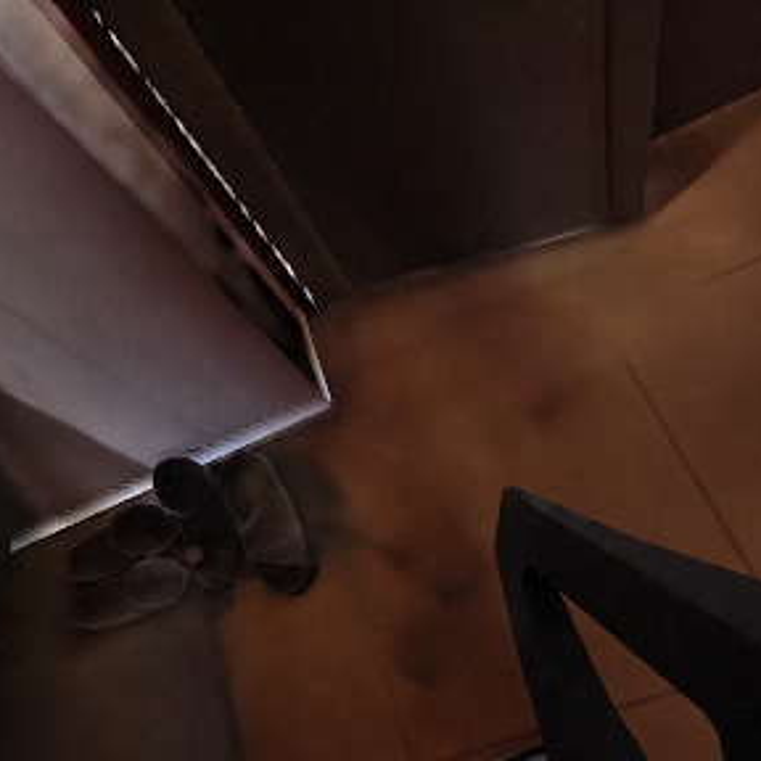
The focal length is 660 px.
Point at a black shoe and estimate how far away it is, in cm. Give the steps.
Location: (188, 498)
Opposite edges: (169, 457), (232, 578)
Size in pixels = √((232 - 169)² + (578 - 457)²) = 136 px
Actual size ≈ 22.6 cm
Depth = focal length × actual size / size in pixels = 660 × 22.6 / 136 = 109.7 cm
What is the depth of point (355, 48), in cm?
77.2
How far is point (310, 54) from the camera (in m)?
0.774
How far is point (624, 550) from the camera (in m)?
0.079
